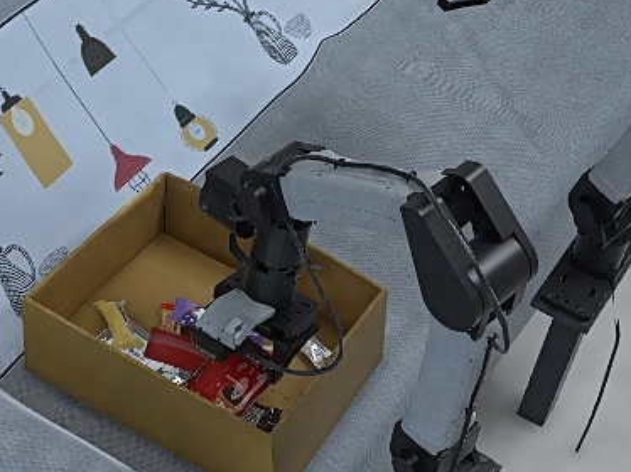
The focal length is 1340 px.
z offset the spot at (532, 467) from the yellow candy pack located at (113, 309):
0.39 m
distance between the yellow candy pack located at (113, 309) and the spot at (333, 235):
0.34 m
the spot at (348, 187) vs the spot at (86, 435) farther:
the spot at (86, 435)
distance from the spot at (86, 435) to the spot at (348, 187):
0.44 m
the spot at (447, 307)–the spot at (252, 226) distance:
0.31 m
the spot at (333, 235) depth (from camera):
1.75 m
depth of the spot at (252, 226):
1.43 m
